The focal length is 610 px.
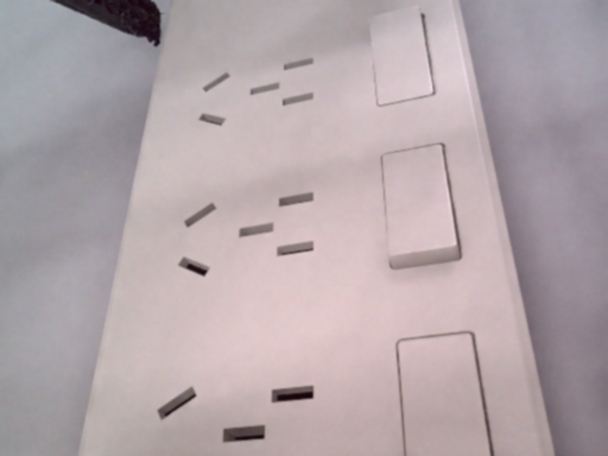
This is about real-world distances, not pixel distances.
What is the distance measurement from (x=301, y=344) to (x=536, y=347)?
2.05 inches

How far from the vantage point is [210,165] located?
5.85 inches

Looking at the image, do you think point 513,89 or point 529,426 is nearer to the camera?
point 529,426

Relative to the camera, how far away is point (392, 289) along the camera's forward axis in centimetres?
11.6

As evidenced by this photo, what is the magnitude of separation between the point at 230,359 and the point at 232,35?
0.322ft

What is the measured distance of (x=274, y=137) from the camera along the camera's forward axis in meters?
0.147

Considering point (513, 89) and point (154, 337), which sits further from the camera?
point (513, 89)

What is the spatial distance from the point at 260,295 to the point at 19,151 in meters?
0.142

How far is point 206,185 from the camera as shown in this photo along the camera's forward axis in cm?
14.5

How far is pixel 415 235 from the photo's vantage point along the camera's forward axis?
0.387ft

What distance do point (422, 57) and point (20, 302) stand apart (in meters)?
0.133

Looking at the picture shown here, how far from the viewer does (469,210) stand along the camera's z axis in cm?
12.1

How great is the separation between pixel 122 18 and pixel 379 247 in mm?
117

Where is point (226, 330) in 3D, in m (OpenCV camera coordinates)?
(-0.015, 0.020, 0.122)

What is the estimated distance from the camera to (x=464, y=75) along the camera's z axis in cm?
14.0

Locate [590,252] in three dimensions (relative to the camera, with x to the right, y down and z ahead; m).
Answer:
(0.064, 0.005, 0.138)

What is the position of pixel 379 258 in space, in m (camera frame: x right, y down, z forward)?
(0.015, 0.006, 0.121)

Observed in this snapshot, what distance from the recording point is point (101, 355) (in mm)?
128

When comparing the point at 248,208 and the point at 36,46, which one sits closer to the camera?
the point at 248,208

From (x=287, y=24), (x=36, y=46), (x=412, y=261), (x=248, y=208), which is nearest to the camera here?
(x=412, y=261)

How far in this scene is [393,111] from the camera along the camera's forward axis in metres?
0.141

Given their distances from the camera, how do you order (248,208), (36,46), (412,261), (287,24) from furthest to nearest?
1. (36,46)
2. (287,24)
3. (248,208)
4. (412,261)
